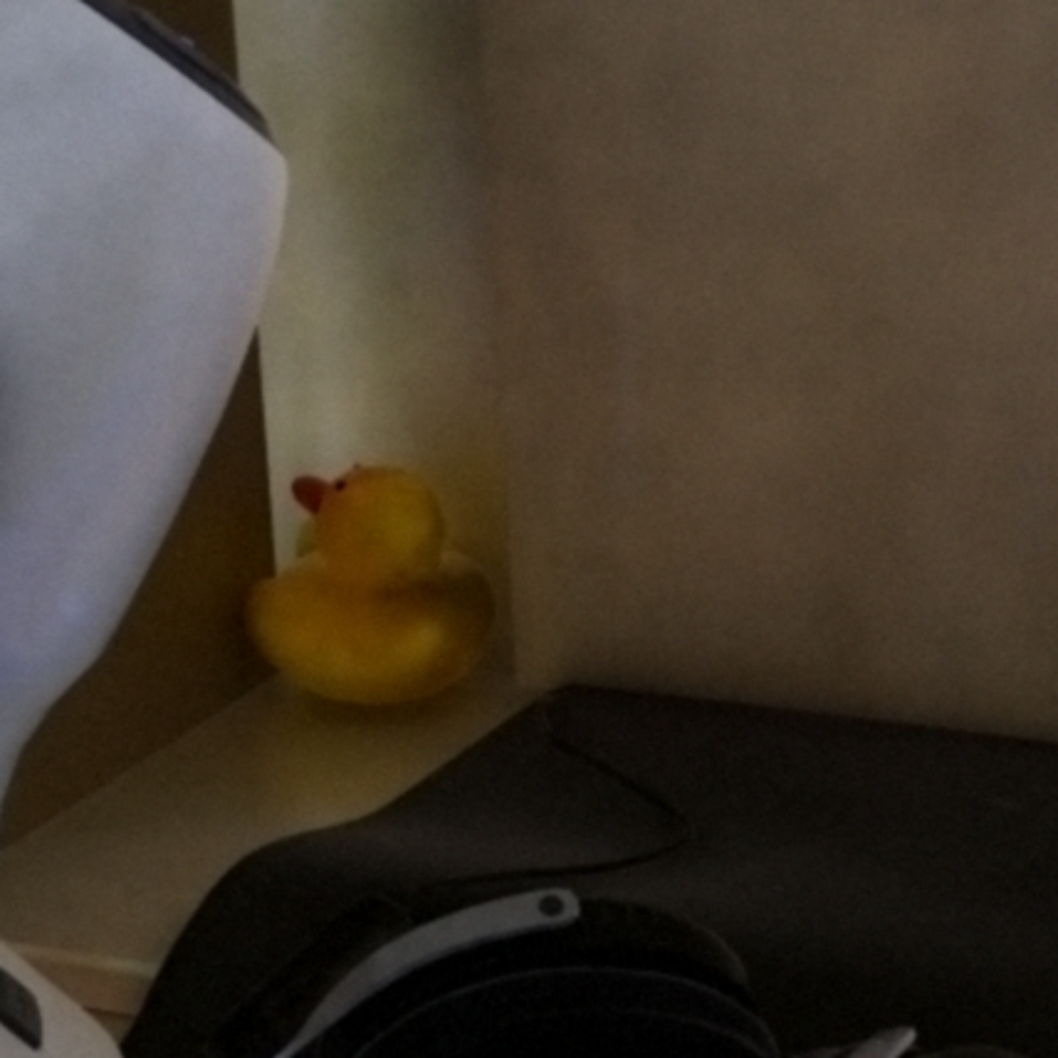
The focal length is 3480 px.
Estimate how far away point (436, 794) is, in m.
1.075
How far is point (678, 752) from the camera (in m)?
1.097
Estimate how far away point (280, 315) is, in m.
1.233
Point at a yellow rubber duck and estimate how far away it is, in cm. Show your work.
Pixel: (404, 629)
Endpoints: (334, 699), (423, 480)
Size in pixels = sqrt((423 - 334)^2 + (699 - 480)^2) = 236 px
Physical size ≈ 7.9 cm
Distance from the camera = focal length * physical size / size in pixels = 3480 * 7.9 / 236 = 116.5 cm
